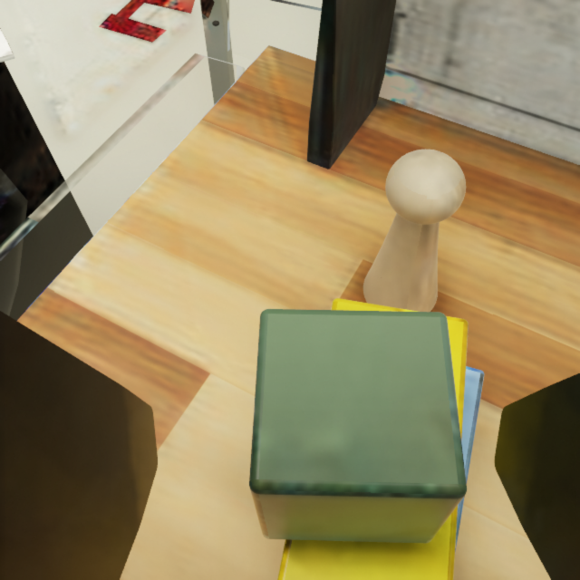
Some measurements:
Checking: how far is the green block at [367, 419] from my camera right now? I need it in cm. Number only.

9

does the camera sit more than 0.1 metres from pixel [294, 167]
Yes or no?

yes

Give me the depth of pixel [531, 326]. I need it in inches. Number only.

8

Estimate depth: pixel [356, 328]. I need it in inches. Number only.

4

